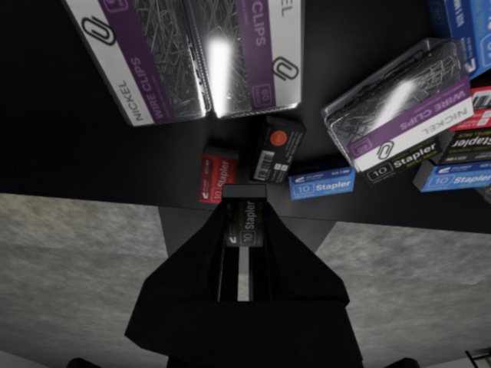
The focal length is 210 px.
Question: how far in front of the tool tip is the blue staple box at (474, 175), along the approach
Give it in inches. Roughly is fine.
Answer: 1 inch

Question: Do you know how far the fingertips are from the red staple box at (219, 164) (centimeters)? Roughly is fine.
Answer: 4 centimeters

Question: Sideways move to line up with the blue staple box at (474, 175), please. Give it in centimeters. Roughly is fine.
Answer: Right by 18 centimeters

